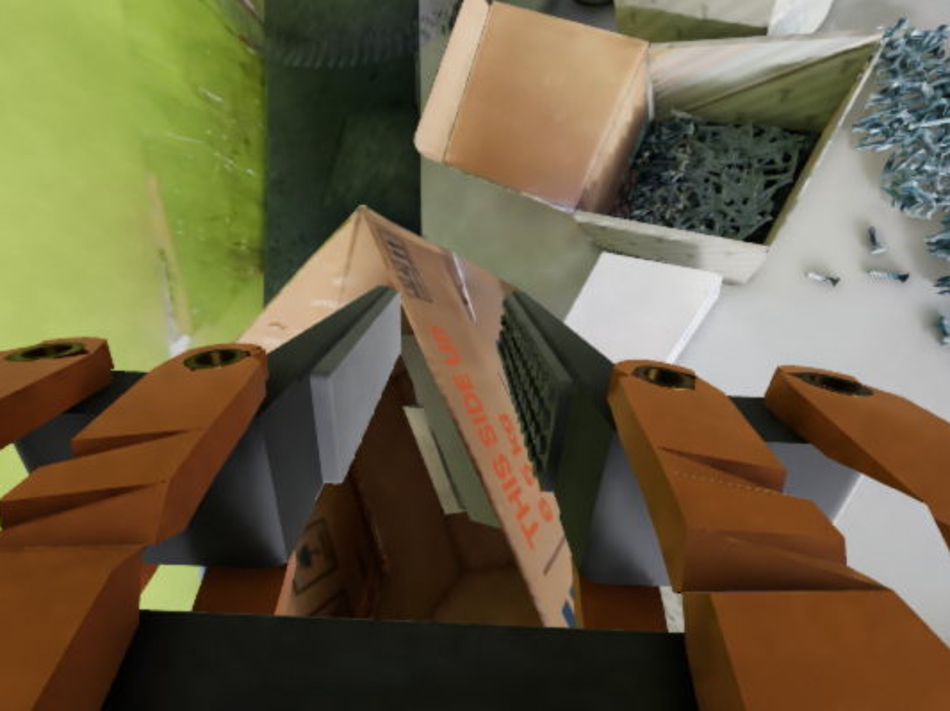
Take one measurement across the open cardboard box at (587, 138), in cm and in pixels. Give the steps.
Physical size ≈ 30.5 cm
Opposite edges: (417, 126), (823, 156)
Size in pixels = sqrt((823 - 417)^2 + (156 - 126)^2) = 407 px
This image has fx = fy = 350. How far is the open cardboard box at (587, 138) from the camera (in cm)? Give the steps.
Distance = focal length * physical size / size in pixels = 350 * 30.5 / 407 = 26.2 cm
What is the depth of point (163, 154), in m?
0.589
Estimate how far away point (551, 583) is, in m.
0.156
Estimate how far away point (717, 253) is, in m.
0.245
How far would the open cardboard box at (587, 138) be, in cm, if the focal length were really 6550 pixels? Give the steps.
Distance = focal length * physical size / size in pixels = 6550 * 30.5 / 407 = 490.8 cm
